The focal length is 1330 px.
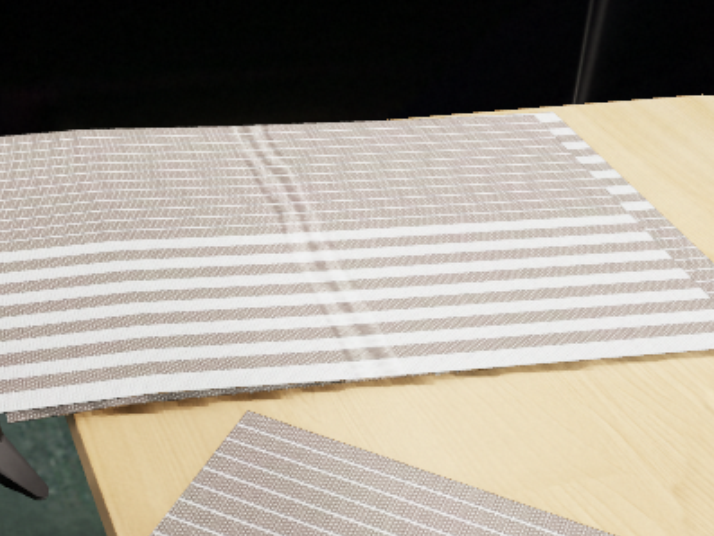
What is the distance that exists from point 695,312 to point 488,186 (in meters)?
0.174

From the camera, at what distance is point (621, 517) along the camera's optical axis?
64.2cm

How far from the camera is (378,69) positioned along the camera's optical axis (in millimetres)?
2126

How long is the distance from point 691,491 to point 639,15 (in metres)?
1.732

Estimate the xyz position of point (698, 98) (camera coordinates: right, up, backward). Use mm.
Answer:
(272, 137, -1098)

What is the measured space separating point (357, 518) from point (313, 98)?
5.105 feet

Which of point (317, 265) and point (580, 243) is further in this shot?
point (580, 243)

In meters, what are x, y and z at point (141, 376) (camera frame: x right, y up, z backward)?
(-0.111, -0.056, -0.677)

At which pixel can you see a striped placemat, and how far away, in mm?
(644, 211), 909 mm

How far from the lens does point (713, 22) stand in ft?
7.522

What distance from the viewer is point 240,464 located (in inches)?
25.04

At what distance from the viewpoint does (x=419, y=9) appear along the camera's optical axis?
209.3 cm

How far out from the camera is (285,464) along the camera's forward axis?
640 mm

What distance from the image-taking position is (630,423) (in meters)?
0.706

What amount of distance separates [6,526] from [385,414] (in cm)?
89.5

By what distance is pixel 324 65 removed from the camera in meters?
2.102
